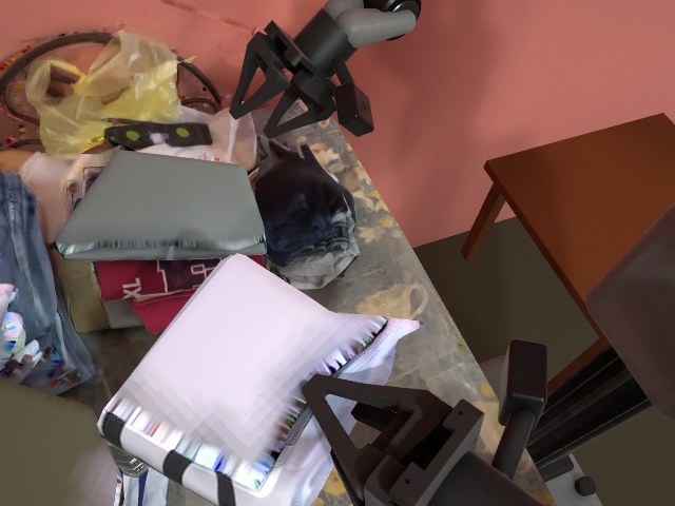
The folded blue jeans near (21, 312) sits 54.9cm from the camera.
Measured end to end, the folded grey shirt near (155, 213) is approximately 22.0cm.
